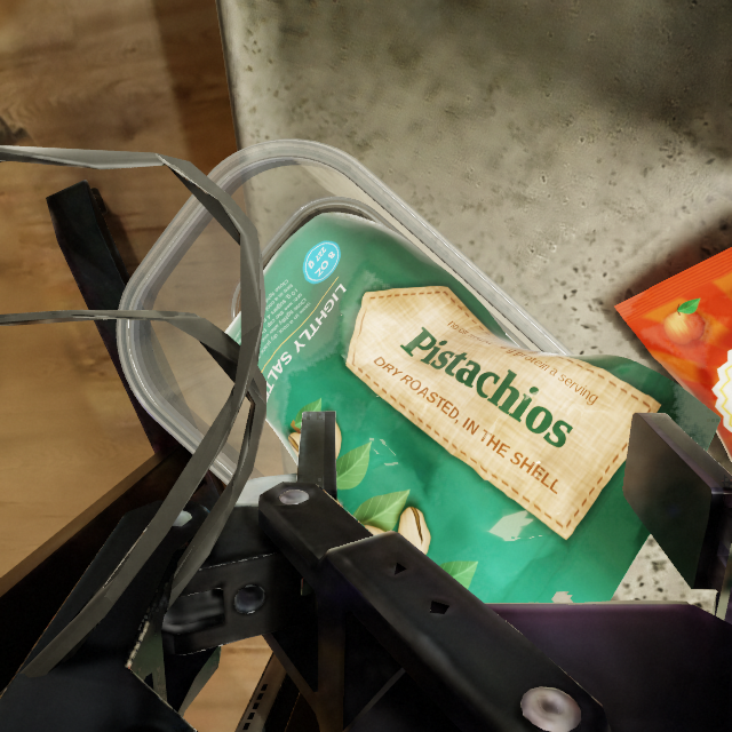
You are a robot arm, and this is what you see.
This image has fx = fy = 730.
Query: Estimate how much forward motion is left before the fingertips draw even with the spot at 573,569.
1: 378 mm
2: 179 mm
3: 84 mm
4: 40 mm
Result: 4: 40 mm
Query: up or down, tool frame, gripper line to the spot at 550,571, how far
1: down: 69 mm
2: up: 69 mm
Result: 1: down: 69 mm
Query: Range to the spot at 309,368?
1: 1730 mm
2: 955 mm
3: 527 mm
4: 291 mm
Result: 4: 291 mm
Query: Moving forward 30 mm along where it's aimed, does the hand stay short of the spot at 550,571?
1: No
2: Yes
Result: 2: Yes
Query: Does the ray from the fingers go within 43 mm of the spot at 573,569?
1: No
2: Yes
Result: 1: No
Query: left or right to line up w/ the spot at 309,368?
1: right
2: left
Result: 2: left
Query: left or right to line up w/ the spot at 550,571?
1: left
2: right
Result: 2: right
